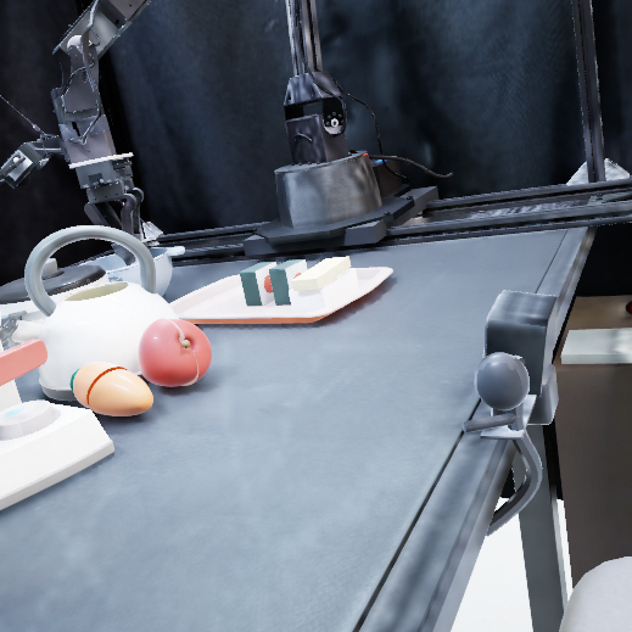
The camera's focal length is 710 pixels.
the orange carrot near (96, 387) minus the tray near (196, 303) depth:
-28 cm
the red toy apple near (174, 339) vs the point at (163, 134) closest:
The red toy apple near (174, 339)
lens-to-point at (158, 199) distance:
124 cm
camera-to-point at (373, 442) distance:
38 cm
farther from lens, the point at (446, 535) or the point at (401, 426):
The point at (401, 426)
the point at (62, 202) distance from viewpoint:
111 cm
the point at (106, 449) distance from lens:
43 cm
